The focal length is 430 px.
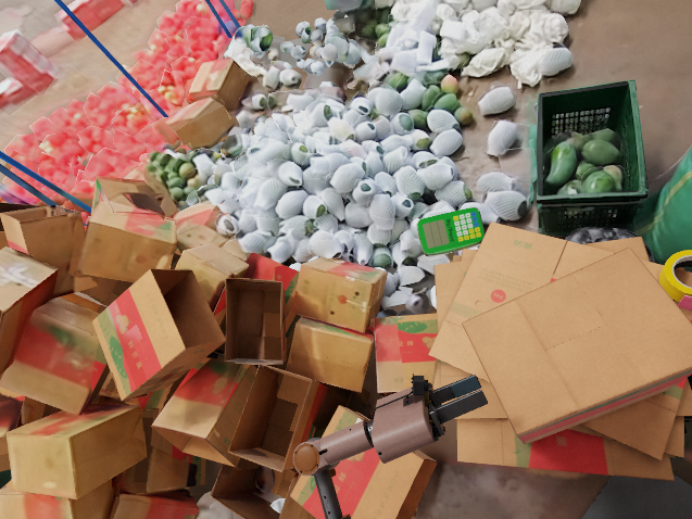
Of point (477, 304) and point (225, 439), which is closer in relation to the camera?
point (477, 304)

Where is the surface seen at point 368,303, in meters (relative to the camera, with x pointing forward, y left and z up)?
(1.642, -0.087, -0.168)

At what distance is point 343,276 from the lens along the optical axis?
5.439 feet

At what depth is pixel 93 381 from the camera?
1.578 m

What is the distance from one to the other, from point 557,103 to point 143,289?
5.859 feet

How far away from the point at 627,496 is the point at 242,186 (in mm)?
1950

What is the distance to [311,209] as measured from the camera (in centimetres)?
200.2

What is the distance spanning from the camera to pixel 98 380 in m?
1.581

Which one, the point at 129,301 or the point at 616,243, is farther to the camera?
the point at 129,301

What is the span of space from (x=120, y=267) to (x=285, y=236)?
699 millimetres

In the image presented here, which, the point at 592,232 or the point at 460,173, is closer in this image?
the point at 592,232

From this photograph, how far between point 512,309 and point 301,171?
1.519m

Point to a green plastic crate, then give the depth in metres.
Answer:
[562, 100], 1.814 metres

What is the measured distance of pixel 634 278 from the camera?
68.1 centimetres

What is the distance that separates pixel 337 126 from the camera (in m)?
2.273

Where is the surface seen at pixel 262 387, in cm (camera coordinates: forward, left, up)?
(156.8, 30.5, -46.5)

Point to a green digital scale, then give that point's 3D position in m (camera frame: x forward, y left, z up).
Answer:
[436,235], at (1.658, -0.348, 0.094)

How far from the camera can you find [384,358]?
162.8cm

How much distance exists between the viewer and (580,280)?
0.711 metres

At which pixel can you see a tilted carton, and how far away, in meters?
(171, 342), 1.301 meters
